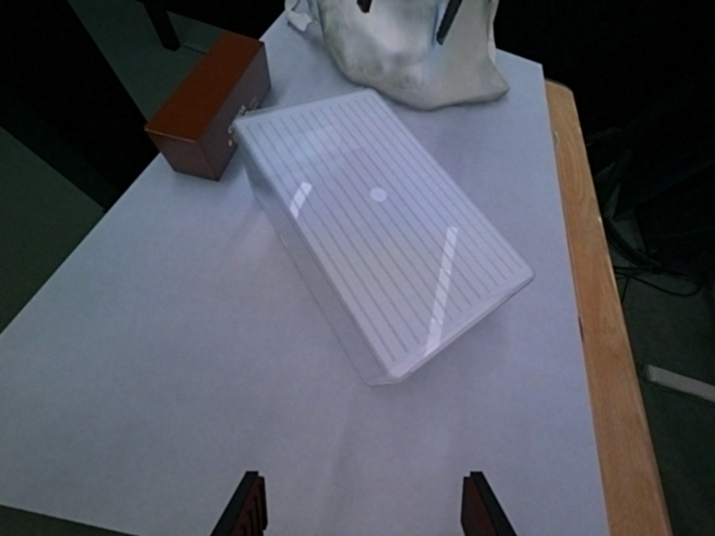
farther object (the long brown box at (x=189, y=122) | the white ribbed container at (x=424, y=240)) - The long brown box
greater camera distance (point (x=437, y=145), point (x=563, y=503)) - Point (x=437, y=145)
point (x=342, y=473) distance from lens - 188 millimetres
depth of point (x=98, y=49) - 447 millimetres
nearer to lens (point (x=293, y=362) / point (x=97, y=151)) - Point (x=293, y=362)
